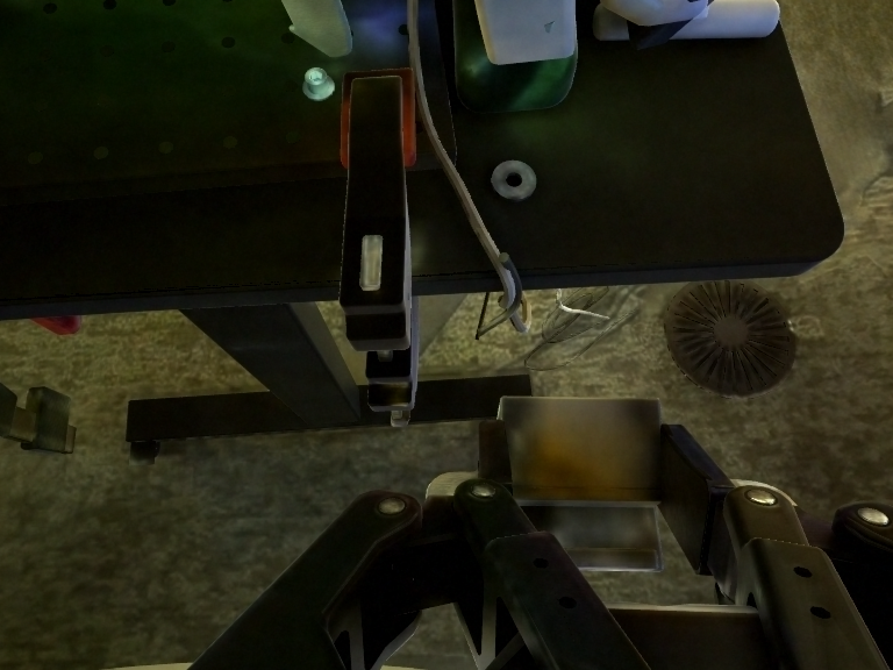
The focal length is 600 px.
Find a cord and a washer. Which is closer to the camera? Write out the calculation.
Cord: at (473, 220), depth: about 22.6 cm
Washer: at (499, 179), depth: about 25.4 cm
Comparison: 22.6 < 25.4
Closer to the camera: cord
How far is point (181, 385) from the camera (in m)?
0.966
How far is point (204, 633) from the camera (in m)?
0.857
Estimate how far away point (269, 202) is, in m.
0.250
